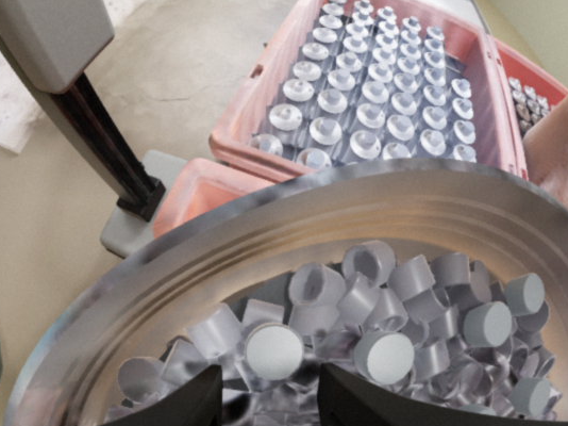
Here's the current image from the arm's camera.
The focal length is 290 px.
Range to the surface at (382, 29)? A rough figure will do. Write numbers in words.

thirty-six centimetres

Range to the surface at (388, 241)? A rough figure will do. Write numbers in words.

eleven centimetres

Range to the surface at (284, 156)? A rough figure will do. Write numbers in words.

thirty-one centimetres

